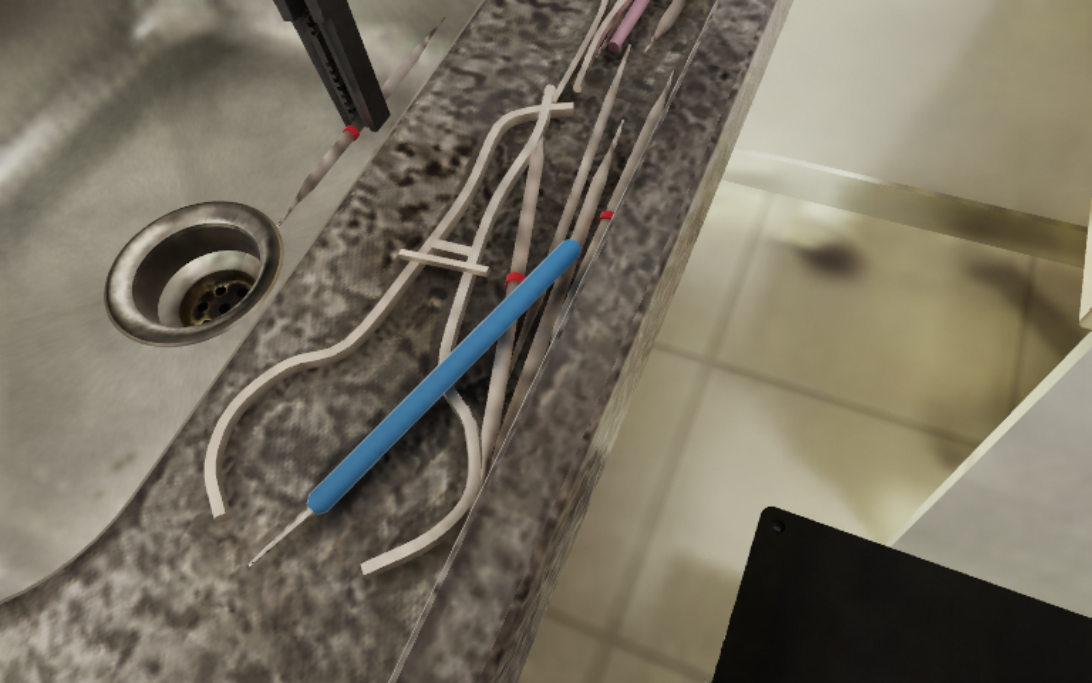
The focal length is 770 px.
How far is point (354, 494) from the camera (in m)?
0.21
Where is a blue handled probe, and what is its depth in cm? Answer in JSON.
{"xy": [339, 484], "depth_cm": 20.8}
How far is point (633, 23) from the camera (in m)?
0.30
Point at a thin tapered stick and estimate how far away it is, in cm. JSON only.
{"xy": [347, 138], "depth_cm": 34.1}
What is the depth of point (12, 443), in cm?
37.0
